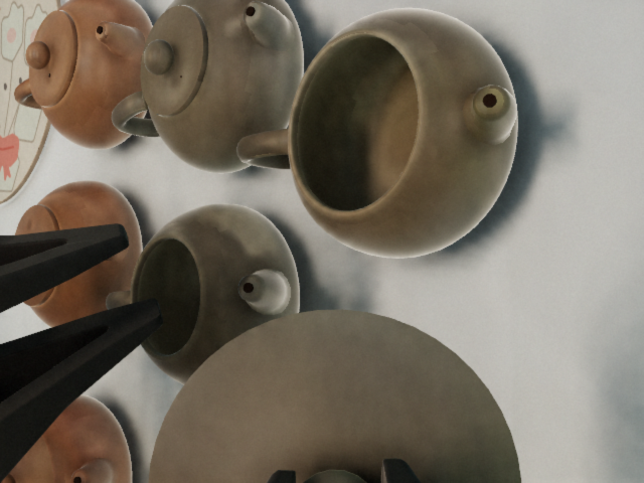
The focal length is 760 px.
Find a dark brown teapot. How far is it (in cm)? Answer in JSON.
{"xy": [381, 102], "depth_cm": 27.7}
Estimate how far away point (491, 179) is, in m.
0.222
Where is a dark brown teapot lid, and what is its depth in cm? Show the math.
Location: (172, 56)
Edge pixels: (165, 116), (183, 5)
Span in pixels = sqrt((183 - 165)^2 + (116 - 5)^2) = 112 px
True span ≈ 4.4 cm
Depth = focal length * true span / span in pixels = 760 * 4.4 / 112 = 29.9 cm
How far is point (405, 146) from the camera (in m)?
0.270
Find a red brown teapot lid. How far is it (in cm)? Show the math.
Location: (59, 32)
Edge pixels: (47, 107), (54, 11)
Span in pixels = sqrt((54 - 47)^2 + (107 - 11)^2) = 96 px
True span ≈ 4.8 cm
Depth = focal length * true span / span in pixels = 760 * 4.8 / 96 = 38.0 cm
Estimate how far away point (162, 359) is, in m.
0.293
